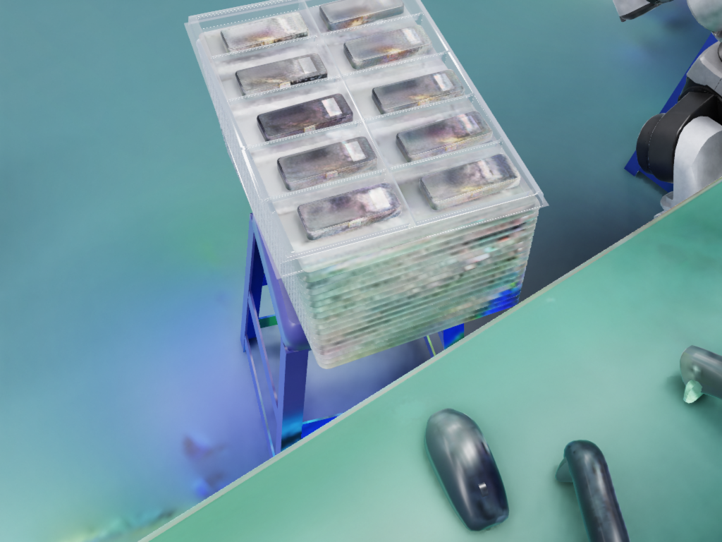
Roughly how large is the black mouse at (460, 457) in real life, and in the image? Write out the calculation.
Physical size ~ 11.3 cm
Opposite edges: (439, 410), (491, 527)
Apparent size = sqrt((491 - 439)**2 + (527 - 410)**2) = 128 px
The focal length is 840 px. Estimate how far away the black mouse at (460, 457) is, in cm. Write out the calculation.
Distance from the camera = focal length * physical size / apparent size = 840 * 11.3 / 128 = 74.2 cm
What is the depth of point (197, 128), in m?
2.06
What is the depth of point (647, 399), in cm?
82.1
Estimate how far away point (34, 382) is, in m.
1.64
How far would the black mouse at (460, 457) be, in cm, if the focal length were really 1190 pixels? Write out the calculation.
Distance from the camera = focal length * physical size / apparent size = 1190 * 11.3 / 128 = 105.1 cm
